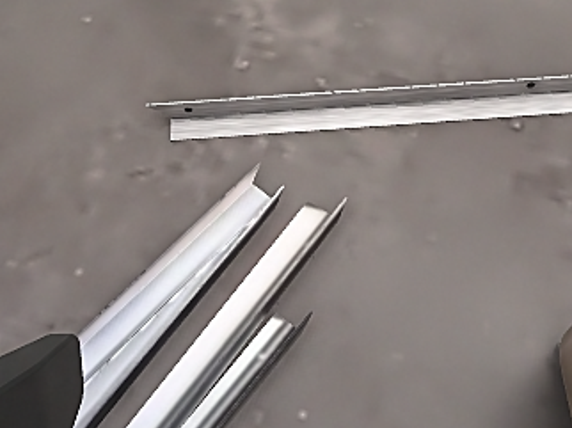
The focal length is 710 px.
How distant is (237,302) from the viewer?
428 millimetres

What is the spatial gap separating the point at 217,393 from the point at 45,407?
318 mm

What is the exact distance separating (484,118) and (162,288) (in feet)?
0.775

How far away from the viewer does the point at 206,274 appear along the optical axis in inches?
17.24

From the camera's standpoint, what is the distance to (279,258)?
0.438 m

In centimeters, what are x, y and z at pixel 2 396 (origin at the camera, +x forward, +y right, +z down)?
(8.8, -3.2, 2.1)

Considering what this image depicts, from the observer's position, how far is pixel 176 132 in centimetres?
48.4

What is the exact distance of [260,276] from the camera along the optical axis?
0.434m

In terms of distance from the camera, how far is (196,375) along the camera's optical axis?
41.1 cm

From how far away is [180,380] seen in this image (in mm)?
411

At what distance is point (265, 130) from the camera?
0.480m

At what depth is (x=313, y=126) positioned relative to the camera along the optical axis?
18.84 inches

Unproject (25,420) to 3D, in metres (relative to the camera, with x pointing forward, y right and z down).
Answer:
(0.093, -0.032, 0.025)

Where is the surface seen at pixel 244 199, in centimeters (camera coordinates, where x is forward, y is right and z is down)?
(45.5, -2.6, -1.0)

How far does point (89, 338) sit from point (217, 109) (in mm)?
165
